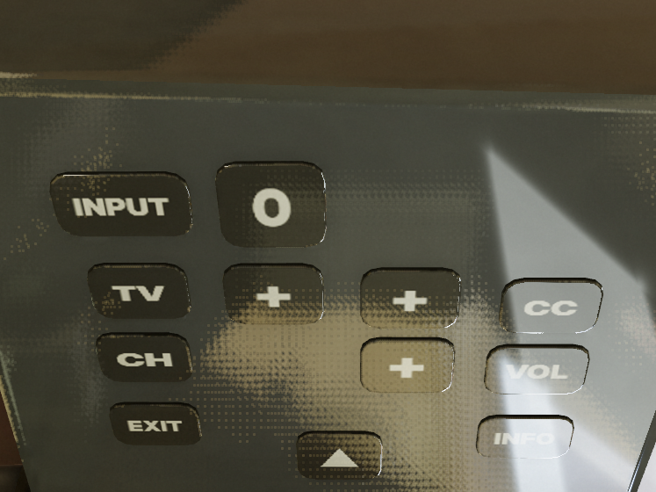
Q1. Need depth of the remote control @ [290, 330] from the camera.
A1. Looks like 81 mm.

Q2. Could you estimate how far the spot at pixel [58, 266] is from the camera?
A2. It's about 77 mm away.

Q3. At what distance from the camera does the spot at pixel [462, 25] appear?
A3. 72 mm or so.

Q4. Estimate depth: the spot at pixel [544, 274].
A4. Roughly 77 mm from the viewpoint.

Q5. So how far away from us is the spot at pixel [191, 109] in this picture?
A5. Somewhere near 67 mm.

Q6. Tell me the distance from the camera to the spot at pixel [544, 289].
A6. 77 mm.

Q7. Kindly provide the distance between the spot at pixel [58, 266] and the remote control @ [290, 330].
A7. About 18 mm apart.

